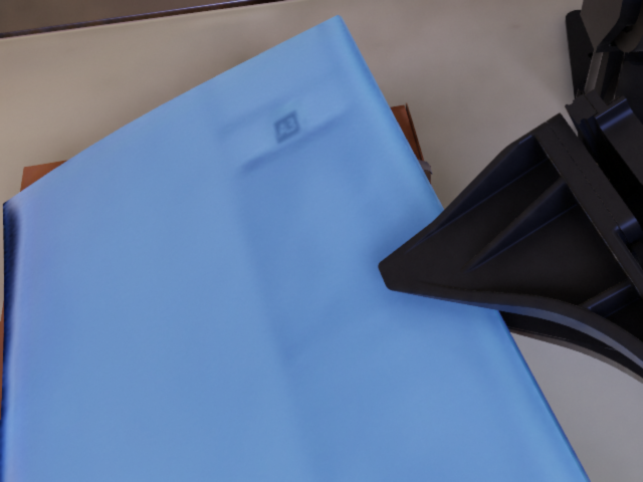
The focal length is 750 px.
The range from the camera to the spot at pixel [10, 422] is 31.6 centimeters.
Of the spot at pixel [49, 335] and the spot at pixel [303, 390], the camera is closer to the spot at pixel [303, 390].
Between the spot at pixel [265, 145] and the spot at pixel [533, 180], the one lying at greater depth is the spot at pixel [265, 145].
